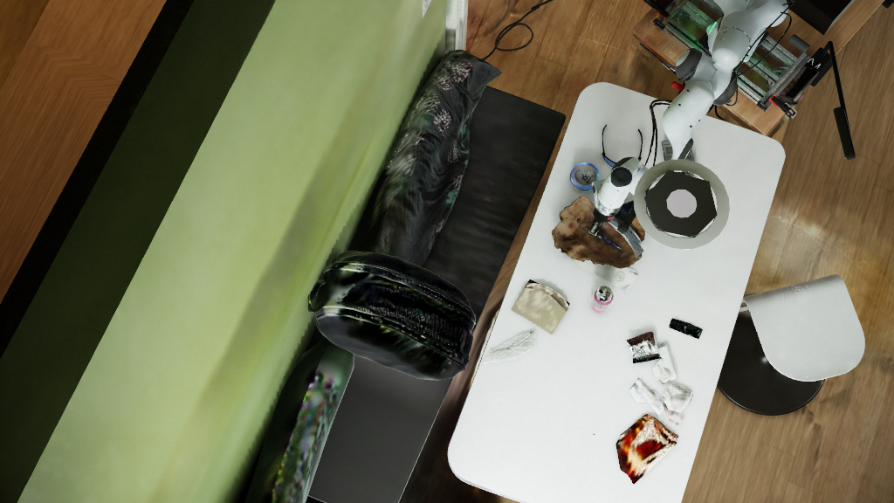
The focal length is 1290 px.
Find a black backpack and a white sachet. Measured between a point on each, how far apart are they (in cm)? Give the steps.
Black backpack: at (422, 315), depth: about 424.3 cm
White sachet: at (649, 396), depth: about 424.2 cm
Gap in the image plane: about 79.0 cm
Depth gap = 424.3 - 424.2 = 0.1 cm
Total distance = sqrt(gap in the image plane^2 + depth gap^2) = sqrt(79.0^2 + 0.1^2) = 79.0 cm
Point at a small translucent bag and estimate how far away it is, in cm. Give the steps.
Location: (496, 354)
Opposite edges: (484, 364), (535, 335)
Span in pixels = sqrt((535 - 484)^2 + (364 - 335)^2) = 59 px
Real span: about 19.7 cm
Distance from the camera = focal length * real span / span in pixels = 1290 * 19.7 / 59 = 430.7 cm
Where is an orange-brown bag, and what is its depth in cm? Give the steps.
Location: (643, 437)
Opposite edges: (619, 466), (664, 424)
Span in pixels = sqrt((664 - 619)^2 + (466 - 424)^2) = 62 px
Real span: about 20.2 cm
Distance from the camera = focal length * real span / span in pixels = 1290 * 20.2 / 62 = 420.3 cm
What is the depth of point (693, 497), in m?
4.877
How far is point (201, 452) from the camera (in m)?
3.555
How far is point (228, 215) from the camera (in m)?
2.924
